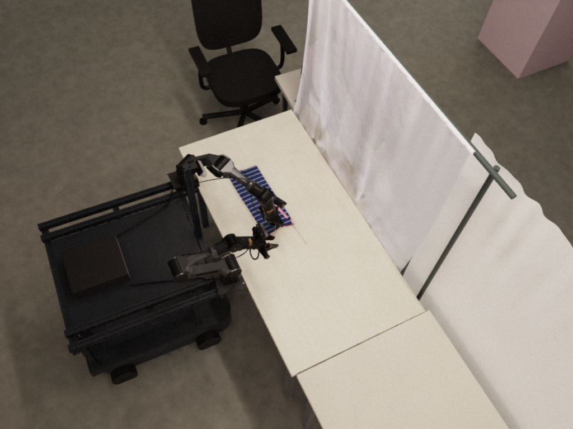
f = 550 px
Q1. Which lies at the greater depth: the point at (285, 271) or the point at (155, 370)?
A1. point at (155, 370)

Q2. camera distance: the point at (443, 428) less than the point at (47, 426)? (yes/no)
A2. Yes.

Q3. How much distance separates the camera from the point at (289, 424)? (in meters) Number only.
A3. 2.94

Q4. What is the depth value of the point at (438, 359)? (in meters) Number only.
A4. 2.42

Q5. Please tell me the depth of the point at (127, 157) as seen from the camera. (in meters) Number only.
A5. 3.87

